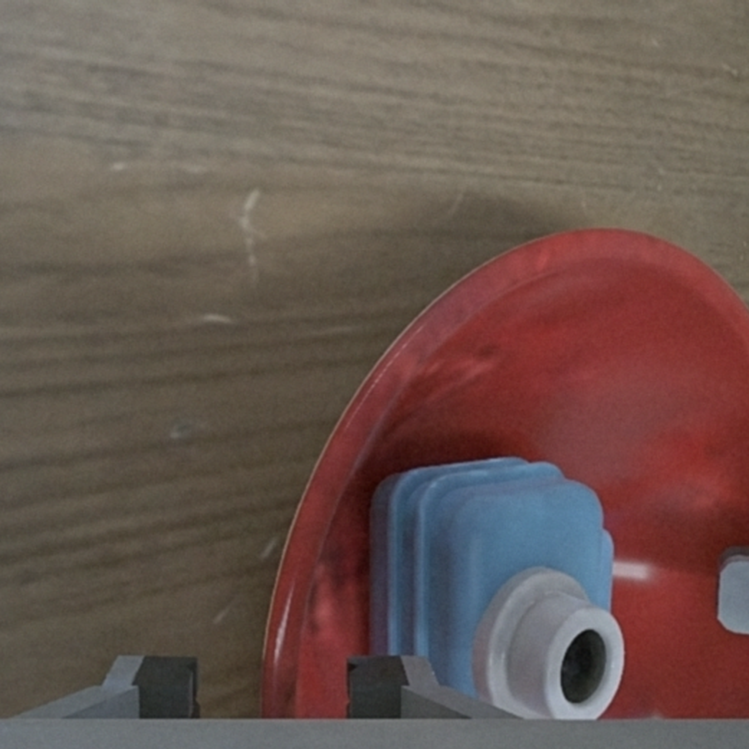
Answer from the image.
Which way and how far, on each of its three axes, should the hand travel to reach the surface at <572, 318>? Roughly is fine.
7 centimetres right, 7 centimetres up, 5 centimetres forward
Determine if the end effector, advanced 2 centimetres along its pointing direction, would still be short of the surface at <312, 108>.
Yes
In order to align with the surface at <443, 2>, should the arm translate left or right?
Right
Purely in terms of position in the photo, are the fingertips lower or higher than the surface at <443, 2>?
Lower
